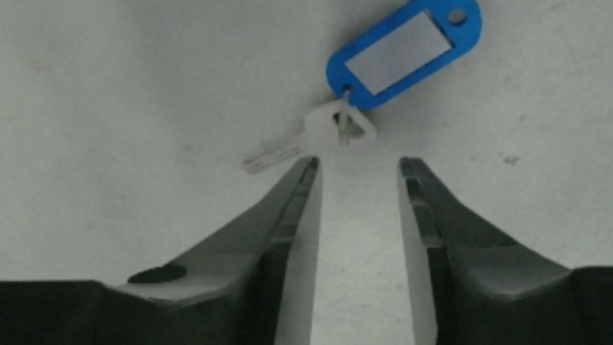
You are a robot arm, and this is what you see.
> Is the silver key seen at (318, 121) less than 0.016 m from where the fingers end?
no
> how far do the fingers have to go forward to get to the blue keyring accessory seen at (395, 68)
Along the gripper's pointing direction, the blue keyring accessory seen at (395, 68) lies ahead of the fingertips by 0.029 m.
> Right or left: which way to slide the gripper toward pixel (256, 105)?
Relative to my fingers, pixel (256, 105) is on my left.
